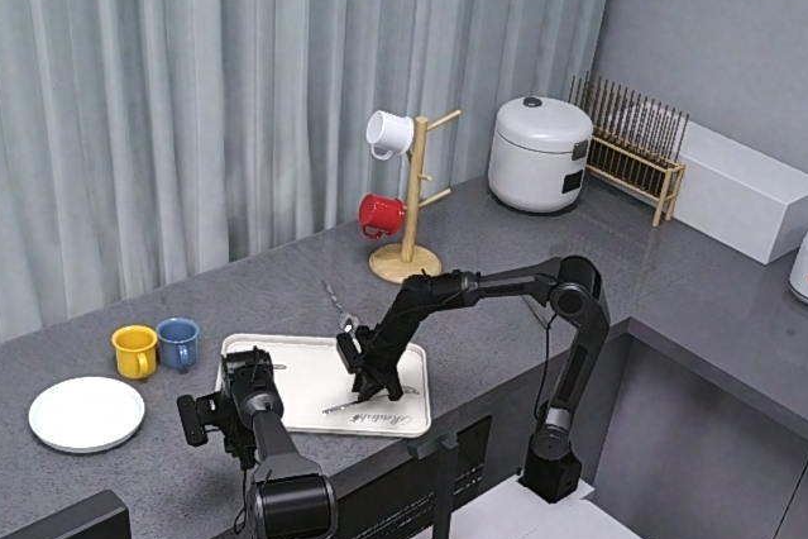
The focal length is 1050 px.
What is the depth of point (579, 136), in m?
2.310
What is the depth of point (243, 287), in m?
2.081
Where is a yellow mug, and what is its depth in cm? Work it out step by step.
Position in the image: (129, 347)
Edge pixels: (134, 326), (134, 377)
Span in pixels = 377 - 326 = 51 px
Actual span: about 9.2 cm
Distance from the camera = focal length * actual span / span in pixels = 1050 * 9.2 / 51 = 189.4 cm
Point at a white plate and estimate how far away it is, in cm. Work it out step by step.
Position in the image: (86, 420)
Edge pixels: (29, 415), (142, 415)
Span in pixels = 142 - 29 = 113 px
Actual span: about 17.9 cm
Distance from the camera = focal length * actual span / span in pixels = 1050 * 17.9 / 113 = 166.3 cm
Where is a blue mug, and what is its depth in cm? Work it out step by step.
Position in the image: (175, 351)
Edge pixels: (177, 317), (177, 369)
Span in pixels = 369 - 317 = 52 px
Actual span: about 9.4 cm
Distance from the camera = focal length * actual span / span in pixels = 1050 * 9.4 / 52 = 189.8 cm
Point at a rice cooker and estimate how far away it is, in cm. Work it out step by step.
Position in the image: (534, 170)
Edge pixels: (530, 211), (548, 98)
Span in pixels = sqrt((548 - 530)^2 + (211 - 98)^2) = 114 px
Actual span: about 26.3 cm
Distance from the camera = focal length * actual span / span in pixels = 1050 * 26.3 / 114 = 242.2 cm
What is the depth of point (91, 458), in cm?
166.2
